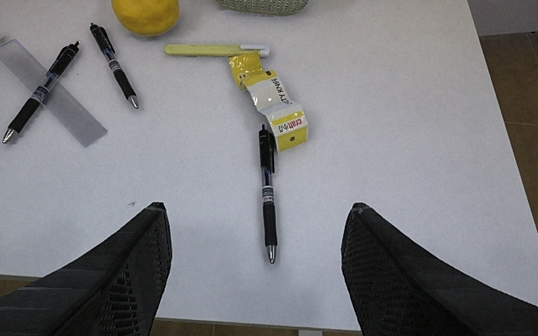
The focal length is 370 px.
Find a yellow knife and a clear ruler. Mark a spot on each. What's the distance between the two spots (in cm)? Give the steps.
Yellow knife: at (188, 50), depth ≈ 43.4 cm
Clear ruler: at (48, 92), depth ≈ 39.0 cm
Offset across the image ≈ 15.0 cm
Depth offset = 43.4 − 39.0 = 4.4 cm
Distance = √(offset across the image² + depth offset²) = √(15.0² + 4.4²) = 15.6 cm
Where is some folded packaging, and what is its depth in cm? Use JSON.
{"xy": [265, 94], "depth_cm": 38.9}
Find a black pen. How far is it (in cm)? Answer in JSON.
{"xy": [102, 42], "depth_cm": 42.8}
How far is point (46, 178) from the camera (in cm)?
35.6
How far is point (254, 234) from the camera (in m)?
0.341
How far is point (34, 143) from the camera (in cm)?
37.4
